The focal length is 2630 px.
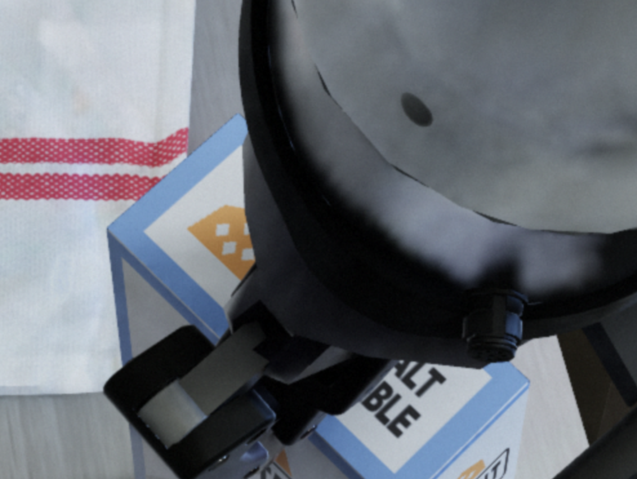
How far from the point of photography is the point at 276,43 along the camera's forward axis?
428mm

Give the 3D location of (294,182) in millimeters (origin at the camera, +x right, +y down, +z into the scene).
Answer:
(-4, -9, 434)

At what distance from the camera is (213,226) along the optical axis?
611 millimetres

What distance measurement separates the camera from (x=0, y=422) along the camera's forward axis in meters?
0.789

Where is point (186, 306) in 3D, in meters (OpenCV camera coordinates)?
(-0.030, 0.015, 0.601)

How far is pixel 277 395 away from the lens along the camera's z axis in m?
0.569

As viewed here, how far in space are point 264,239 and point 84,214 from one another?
33.7 cm

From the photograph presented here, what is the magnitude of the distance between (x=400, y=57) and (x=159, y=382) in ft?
0.482

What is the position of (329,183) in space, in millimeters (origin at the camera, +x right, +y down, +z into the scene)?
(2, -9, 430)

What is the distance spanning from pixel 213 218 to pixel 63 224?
218 millimetres

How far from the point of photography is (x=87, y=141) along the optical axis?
841 mm

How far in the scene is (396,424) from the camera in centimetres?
58.5

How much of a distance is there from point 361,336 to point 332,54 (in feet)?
0.326

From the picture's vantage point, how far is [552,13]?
1.133 feet

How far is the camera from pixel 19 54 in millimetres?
857

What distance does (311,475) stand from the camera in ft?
1.982

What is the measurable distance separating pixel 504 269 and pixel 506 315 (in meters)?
0.012

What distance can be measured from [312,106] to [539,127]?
0.050m
